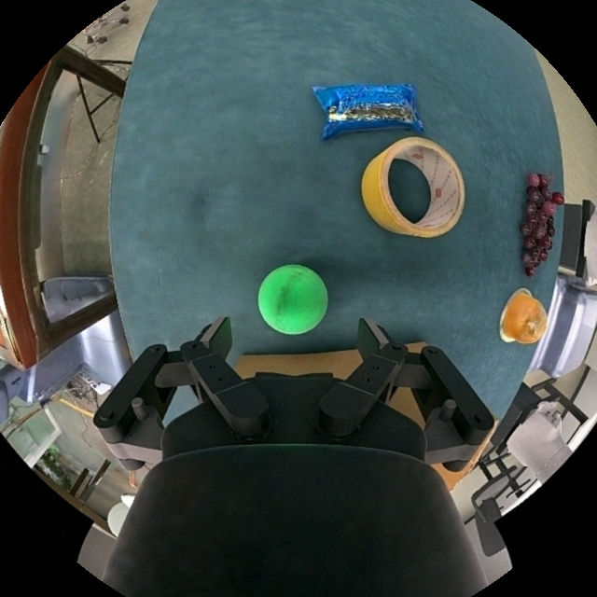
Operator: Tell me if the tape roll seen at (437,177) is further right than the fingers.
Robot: yes
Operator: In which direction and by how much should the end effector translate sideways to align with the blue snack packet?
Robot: 7.2cm right
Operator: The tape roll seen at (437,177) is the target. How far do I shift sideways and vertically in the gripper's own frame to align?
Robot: 14.6cm right, then 12.6cm up
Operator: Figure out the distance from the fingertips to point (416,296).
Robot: approximately 17.1cm
